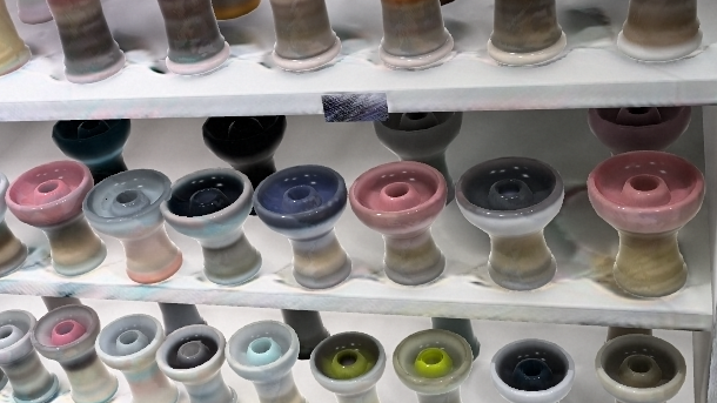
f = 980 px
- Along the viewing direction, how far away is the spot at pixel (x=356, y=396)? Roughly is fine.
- 72 cm
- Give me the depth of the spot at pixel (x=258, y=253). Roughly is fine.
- 70 cm
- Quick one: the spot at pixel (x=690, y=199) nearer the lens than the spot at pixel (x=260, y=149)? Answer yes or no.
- Yes
